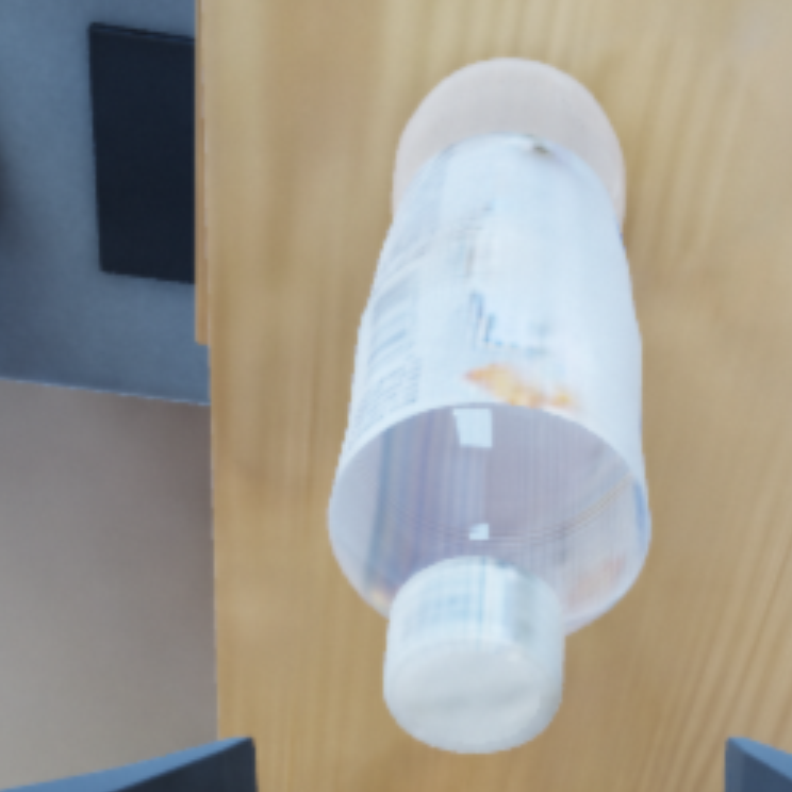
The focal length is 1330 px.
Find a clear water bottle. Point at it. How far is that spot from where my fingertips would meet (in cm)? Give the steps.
Where the fingertips would meet: pixel (490, 781), depth ≈ 18.0 cm
Clear water bottle: pixel (525, 289), depth ≈ 25.9 cm
Ahead = object depth - fingertip depth = 25.9 - 18.0 = 7.9 cm
Right of the fingertips ≈ 0.3 cm
Down from the fingertips ≈ -7.5 cm
Straight-line distance = √(ahead² + right² + down²) = √(7.9² + 0.3² + (-7.5)²) = 10.9 cm
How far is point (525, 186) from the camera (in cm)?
29.5
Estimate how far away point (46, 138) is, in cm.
97.6
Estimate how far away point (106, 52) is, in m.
0.93
